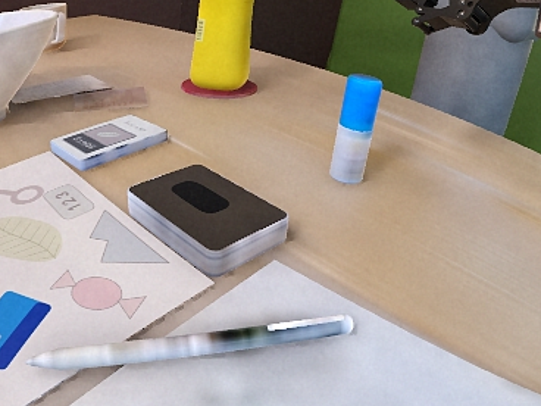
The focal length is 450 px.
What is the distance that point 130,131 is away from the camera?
0.370 m

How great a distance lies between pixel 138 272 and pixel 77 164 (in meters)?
0.142

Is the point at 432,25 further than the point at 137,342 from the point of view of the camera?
Yes

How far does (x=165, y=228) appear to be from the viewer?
24.7cm

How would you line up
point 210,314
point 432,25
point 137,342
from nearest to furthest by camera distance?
1. point 137,342
2. point 210,314
3. point 432,25

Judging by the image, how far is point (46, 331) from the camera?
0.606 ft

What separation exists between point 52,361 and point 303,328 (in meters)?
0.109

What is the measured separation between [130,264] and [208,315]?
0.058 meters

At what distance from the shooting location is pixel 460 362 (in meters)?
0.186

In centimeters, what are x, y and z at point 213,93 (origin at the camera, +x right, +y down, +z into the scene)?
(-6.5, -12.4, 50.0)

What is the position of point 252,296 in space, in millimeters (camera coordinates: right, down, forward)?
(-9, 46, 218)

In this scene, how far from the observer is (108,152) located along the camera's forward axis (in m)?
0.335

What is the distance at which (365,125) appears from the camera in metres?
0.316

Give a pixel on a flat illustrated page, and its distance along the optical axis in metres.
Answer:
(34, 283), 0.212 metres

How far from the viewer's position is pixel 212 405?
16.1 centimetres

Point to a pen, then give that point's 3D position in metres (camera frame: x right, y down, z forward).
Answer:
(162, 352), at (-0.045, 0.059, 0.173)

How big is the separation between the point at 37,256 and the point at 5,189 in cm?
9.6

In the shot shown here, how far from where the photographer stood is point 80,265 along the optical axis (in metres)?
0.227

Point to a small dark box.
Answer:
(203, 211)
